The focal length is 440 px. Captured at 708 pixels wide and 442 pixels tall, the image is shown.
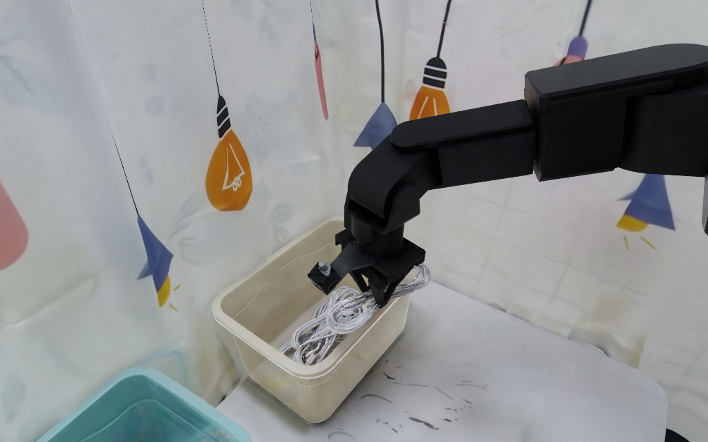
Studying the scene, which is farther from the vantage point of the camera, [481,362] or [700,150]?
[481,362]

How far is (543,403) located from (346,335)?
341mm

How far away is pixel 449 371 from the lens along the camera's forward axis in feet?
2.487

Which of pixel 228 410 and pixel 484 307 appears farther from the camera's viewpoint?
pixel 484 307

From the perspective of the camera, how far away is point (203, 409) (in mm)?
523

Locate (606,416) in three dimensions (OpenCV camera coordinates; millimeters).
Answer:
(396, 307, 691)

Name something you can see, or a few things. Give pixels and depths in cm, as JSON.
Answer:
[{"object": "white cable hank", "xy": [373, 305], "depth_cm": 58.2}]

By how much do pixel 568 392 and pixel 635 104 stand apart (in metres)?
0.501

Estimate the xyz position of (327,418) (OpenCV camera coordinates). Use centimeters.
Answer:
(-4.1, 30.4, 67.9)

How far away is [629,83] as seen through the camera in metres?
0.411

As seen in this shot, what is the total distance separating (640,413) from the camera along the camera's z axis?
69.6cm

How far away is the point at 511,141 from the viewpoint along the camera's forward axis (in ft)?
1.511

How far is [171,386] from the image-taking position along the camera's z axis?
549 millimetres

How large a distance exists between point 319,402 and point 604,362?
509 mm

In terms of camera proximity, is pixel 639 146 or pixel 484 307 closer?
pixel 639 146

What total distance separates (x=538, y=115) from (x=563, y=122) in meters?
0.025

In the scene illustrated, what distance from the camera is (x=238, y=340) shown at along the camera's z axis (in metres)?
0.679

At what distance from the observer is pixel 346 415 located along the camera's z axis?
0.693 metres
